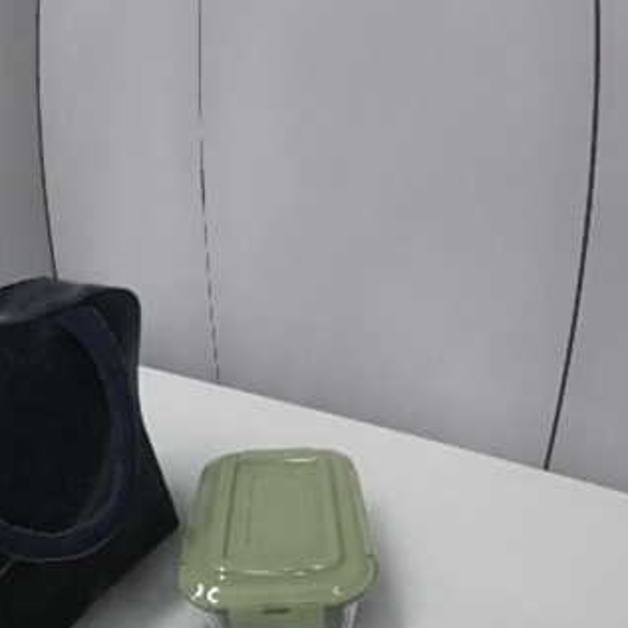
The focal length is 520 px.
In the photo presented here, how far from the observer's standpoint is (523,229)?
39.0cm

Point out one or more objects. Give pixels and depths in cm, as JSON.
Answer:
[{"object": "green lid", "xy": [309, 525], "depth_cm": 26.2}]

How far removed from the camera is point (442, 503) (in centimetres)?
36.8

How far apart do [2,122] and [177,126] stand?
1.224 feet

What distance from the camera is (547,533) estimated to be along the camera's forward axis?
326 mm

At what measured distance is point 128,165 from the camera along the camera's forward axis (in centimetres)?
65.5

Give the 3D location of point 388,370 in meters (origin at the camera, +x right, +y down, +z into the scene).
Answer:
(0.072, 0.054, 0.497)

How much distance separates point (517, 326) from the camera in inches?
16.16

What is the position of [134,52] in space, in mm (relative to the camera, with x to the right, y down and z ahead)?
(-229, -348, 600)

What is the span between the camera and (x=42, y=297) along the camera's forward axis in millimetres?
254

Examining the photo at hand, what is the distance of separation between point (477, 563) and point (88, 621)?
0.257 meters

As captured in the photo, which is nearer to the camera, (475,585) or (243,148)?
(475,585)

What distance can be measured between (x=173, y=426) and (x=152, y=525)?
186 mm

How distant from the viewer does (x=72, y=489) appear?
23.5cm

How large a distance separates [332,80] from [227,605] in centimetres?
43.2

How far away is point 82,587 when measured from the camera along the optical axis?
259 mm

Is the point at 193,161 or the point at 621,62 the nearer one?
the point at 621,62
